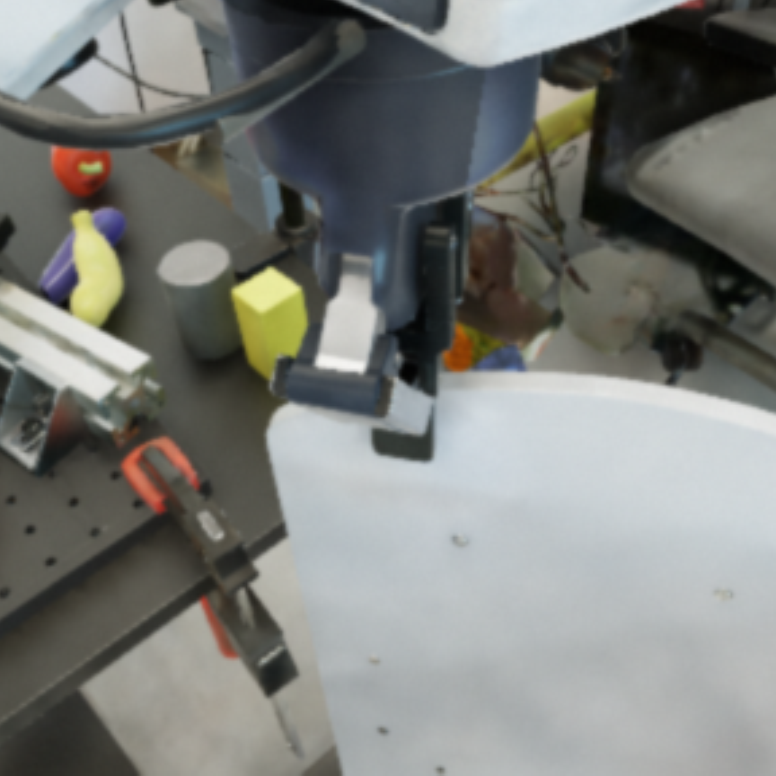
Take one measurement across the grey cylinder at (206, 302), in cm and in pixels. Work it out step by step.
True size ≈ 7.4 cm
Edge pixels: (186, 242), (224, 355)
Size in the image = √((224 − 186)² + (355 − 242)²) = 119 px
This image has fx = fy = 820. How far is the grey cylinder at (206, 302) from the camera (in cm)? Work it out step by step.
Distance from the camera = focal length × true size / size in the image = 820 × 7.4 / 119 = 51.0 cm
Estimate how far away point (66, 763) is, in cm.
55.8
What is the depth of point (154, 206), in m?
0.660
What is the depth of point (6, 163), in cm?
73.9
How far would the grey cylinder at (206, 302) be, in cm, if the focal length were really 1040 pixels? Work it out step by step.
Distance from the camera = focal length × true size / size in the image = 1040 × 7.4 / 119 = 64.7 cm
